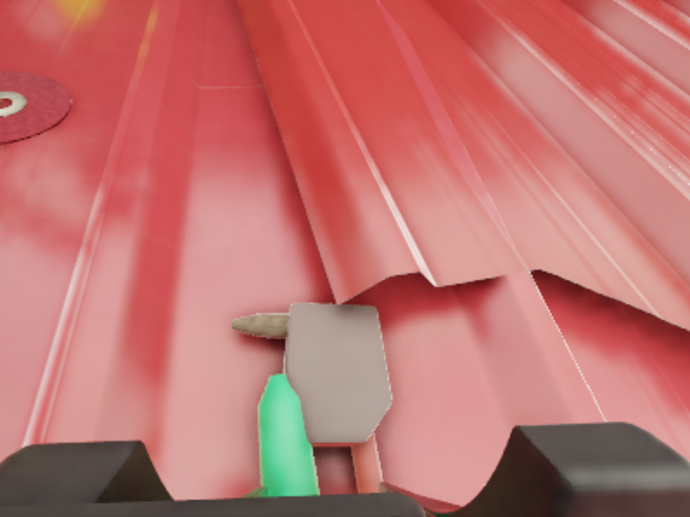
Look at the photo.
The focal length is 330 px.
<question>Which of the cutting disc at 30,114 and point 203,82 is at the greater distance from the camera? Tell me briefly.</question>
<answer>Depth comparison of the cutting disc at 30,114 and point 203,82: the farther is point 203,82.</answer>
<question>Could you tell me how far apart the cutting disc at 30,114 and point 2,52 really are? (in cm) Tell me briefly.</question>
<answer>The straight-line distance between the cutting disc at 30,114 and point 2,52 is 11.5 centimeters.</answer>
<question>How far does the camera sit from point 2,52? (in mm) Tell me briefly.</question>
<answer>Point 2,52 appears at a camera distance of 316 millimeters.</answer>
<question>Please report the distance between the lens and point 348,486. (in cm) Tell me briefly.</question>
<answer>The camera sees point 348,486 at a depth of 16.3 centimeters.</answer>
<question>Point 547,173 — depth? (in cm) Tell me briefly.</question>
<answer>In this image, the depth of point 547,173 is roughly 32.6 centimeters.</answer>
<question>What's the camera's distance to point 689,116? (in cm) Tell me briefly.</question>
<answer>Relative to the camera, point 689,116 sits at a depth of 46.0 centimeters.</answer>
